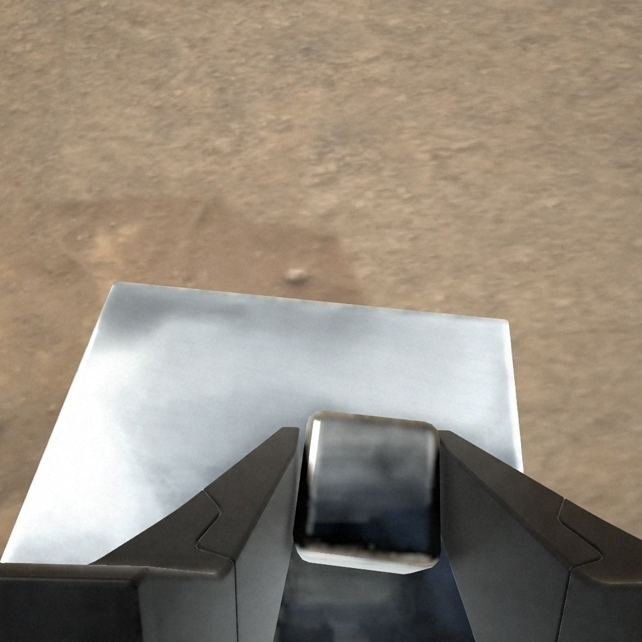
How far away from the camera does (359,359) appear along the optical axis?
146 millimetres

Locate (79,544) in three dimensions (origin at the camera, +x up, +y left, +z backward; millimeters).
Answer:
(-56, 61, -120)

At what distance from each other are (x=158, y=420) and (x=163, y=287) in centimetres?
4.6

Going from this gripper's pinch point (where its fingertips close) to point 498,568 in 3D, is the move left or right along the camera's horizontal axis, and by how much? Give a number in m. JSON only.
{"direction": "right", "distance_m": 0.019}

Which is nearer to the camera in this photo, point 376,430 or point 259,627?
point 259,627

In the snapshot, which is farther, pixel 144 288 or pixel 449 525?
pixel 144 288

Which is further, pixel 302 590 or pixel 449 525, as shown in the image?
pixel 302 590

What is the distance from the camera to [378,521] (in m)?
0.086

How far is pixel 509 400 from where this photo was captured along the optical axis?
0.140 meters

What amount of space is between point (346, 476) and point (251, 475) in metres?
0.021

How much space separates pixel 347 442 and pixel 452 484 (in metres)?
0.021

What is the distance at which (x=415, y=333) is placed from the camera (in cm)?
15.1

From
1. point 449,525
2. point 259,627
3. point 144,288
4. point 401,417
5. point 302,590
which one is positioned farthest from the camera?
point 144,288

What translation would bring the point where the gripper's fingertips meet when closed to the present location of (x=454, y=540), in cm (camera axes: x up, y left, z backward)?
(-1.1, -1.7, 1.9)

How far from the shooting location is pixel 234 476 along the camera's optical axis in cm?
7.7

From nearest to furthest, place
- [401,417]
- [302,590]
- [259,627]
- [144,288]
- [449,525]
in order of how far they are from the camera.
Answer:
1. [259,627]
2. [449,525]
3. [302,590]
4. [401,417]
5. [144,288]

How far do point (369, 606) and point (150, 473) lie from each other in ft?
0.215

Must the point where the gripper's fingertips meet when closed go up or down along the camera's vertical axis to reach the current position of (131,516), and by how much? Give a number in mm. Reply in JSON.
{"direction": "down", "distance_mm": 21}

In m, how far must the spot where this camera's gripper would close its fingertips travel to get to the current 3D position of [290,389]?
0.039

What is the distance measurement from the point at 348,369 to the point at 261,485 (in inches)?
2.89

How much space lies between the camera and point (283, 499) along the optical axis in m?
0.080

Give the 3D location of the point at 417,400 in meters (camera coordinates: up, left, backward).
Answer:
(-0.023, -0.028, -0.140)

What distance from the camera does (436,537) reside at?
0.279 ft

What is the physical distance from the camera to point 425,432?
3.70 inches

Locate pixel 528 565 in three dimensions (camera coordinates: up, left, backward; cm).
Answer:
(-3.2, -2.7, -6.3)

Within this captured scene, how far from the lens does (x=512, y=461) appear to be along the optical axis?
0.131 metres
